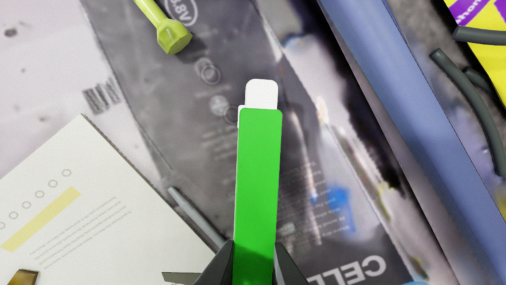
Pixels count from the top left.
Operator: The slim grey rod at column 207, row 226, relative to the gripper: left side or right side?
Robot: left
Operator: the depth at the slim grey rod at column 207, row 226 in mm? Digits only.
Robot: 128
